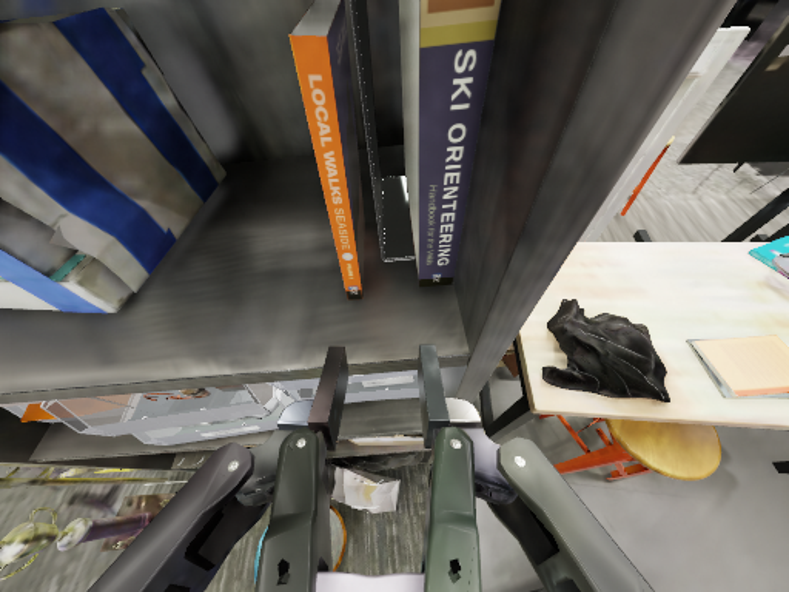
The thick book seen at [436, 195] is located 11 cm from the end effector's fingertips.
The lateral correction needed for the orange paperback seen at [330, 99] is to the left.
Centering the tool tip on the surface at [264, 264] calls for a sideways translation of 14 cm left.
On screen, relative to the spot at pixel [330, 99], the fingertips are lower.
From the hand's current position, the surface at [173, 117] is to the left.
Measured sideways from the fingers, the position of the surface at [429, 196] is 3 cm right.
